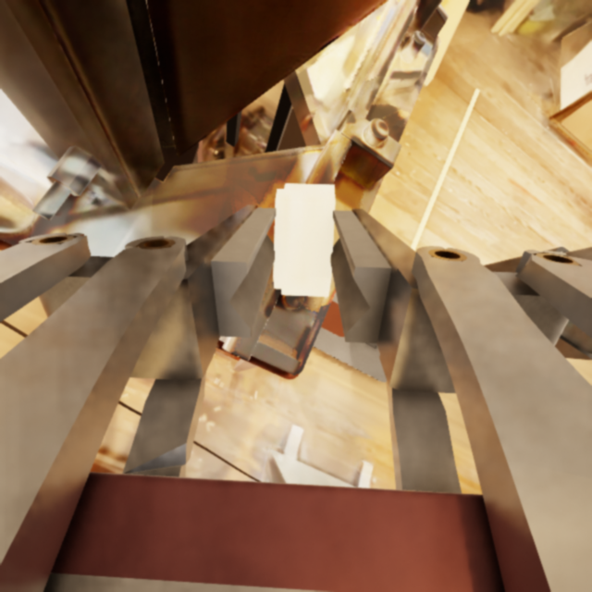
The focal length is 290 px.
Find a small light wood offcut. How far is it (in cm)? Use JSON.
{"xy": [310, 259], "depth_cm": 11.6}
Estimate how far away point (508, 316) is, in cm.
3.1
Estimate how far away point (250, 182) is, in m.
0.20
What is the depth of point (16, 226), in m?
0.15
